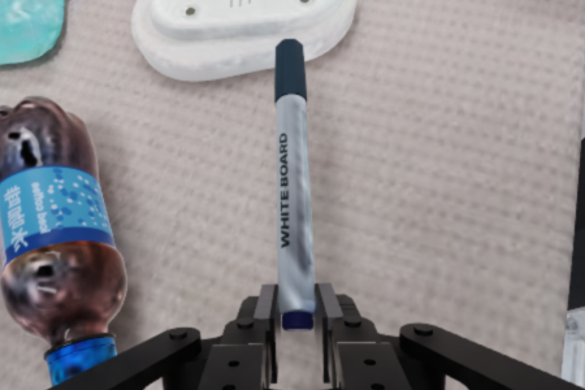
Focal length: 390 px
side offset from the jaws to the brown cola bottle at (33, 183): left: 5 inches
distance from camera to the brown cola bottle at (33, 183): 7 inches
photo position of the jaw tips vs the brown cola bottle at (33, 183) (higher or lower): lower
